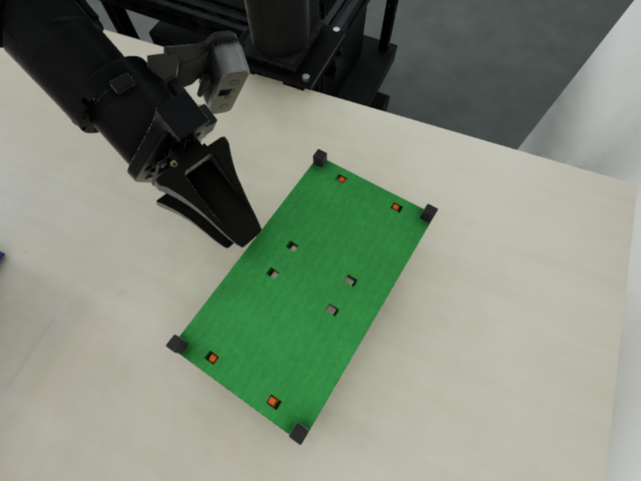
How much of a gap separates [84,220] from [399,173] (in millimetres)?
352

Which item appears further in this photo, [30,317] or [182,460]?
[30,317]

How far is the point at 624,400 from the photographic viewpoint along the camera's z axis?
280 mm

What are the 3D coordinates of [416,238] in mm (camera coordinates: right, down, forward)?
(79, -1, 285)

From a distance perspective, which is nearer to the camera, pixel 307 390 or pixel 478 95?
pixel 307 390

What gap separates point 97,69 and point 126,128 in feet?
0.126

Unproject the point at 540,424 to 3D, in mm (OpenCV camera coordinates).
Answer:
(186, 156, 283)

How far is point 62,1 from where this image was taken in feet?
0.738

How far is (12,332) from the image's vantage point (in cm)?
32.2

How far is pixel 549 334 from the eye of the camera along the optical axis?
31.5 centimetres

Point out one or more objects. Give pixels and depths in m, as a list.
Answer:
- field (262,313): 0.260 m

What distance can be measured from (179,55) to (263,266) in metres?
0.163

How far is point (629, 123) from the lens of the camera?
1.471ft

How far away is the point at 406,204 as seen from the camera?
299mm

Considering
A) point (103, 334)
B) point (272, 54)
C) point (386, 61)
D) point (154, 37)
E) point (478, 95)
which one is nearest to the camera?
point (103, 334)

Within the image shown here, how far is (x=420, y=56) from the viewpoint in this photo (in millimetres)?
1554

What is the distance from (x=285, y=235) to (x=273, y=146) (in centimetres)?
16.4

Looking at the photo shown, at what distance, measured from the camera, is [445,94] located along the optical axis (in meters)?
1.459
